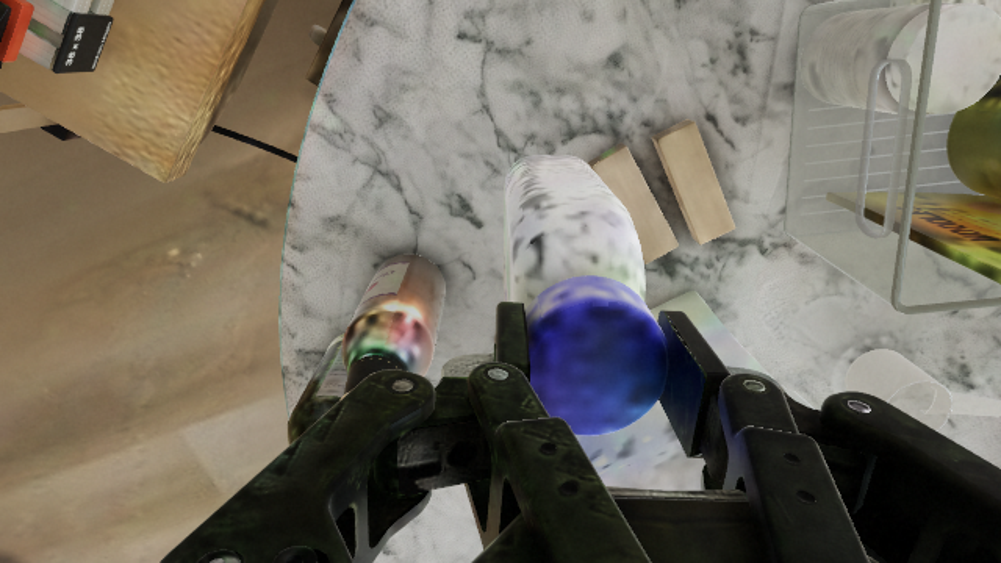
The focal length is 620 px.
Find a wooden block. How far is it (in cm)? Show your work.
Pixel: (695, 188)
Opposite edges: (672, 126), (716, 237)
Size in pixels = sqrt((716 - 672)^2 + (237 - 126)^2) = 119 px
Actual size ≈ 7.7 cm
Distance = focal length * actual size / size in pixels = 620 * 7.7 / 119 = 40.1 cm
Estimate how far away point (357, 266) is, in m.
0.42
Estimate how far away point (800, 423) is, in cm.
12.2
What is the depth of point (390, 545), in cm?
50.0
